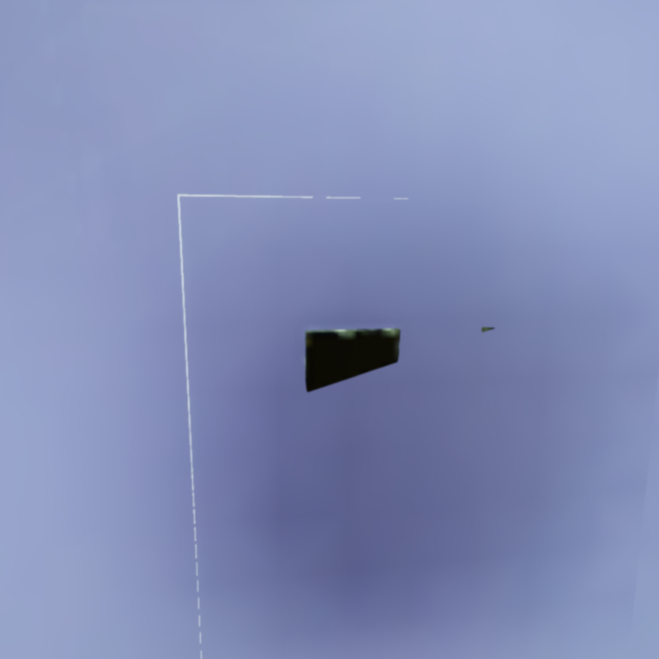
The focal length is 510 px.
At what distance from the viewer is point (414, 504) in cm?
13.8

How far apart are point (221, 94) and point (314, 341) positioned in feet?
0.20

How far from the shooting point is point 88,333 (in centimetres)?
11.8

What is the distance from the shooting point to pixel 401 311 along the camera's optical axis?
13.0cm

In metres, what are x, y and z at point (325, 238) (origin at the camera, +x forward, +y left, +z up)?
(0.124, 0.001, 0.022)

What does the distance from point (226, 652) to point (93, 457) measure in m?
0.06

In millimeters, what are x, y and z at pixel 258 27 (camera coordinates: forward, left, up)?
(114, 16, 68)

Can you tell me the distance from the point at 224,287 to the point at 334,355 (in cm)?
3.2

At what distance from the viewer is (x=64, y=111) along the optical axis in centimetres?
11.1

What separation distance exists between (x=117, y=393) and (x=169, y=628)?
6.4cm

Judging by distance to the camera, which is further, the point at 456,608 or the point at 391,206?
the point at 456,608

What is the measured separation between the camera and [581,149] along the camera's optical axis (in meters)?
0.13

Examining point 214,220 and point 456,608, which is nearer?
point 214,220

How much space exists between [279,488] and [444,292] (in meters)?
0.07

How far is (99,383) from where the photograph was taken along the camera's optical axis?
120 mm

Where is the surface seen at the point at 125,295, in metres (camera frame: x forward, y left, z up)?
(0.118, 0.047, 0.008)

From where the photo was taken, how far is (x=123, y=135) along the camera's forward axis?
11.3cm

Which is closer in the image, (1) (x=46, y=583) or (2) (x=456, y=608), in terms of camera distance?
(1) (x=46, y=583)

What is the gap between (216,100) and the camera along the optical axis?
4.53 inches

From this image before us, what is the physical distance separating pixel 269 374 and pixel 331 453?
2.7 centimetres

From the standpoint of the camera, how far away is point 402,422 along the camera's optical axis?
0.13 m
